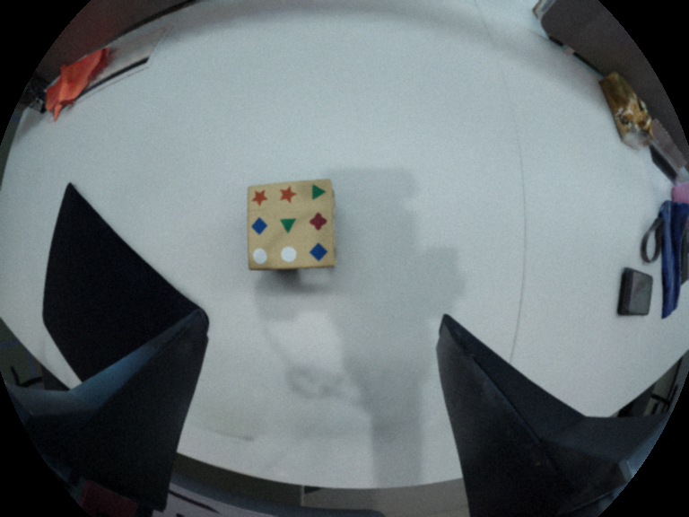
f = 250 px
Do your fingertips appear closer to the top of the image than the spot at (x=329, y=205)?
No.

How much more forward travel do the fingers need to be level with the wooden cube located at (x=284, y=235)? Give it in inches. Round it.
Along the gripper's pointing direction, the wooden cube located at (x=284, y=235) lies ahead of the fingertips by 3 in.

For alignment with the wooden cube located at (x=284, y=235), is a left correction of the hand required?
yes

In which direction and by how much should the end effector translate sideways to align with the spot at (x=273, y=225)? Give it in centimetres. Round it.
For the fingers to line up with the spot at (x=273, y=225), the hand should shift 4 cm left.

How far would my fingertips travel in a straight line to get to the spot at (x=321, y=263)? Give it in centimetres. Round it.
The gap between the jaw tips and the spot at (x=321, y=263) is about 7 cm.

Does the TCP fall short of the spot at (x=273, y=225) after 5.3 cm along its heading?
yes

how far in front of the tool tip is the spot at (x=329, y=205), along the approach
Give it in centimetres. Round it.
The fingertips would draw even with the spot at (x=329, y=205) after a forward move of 9 cm.

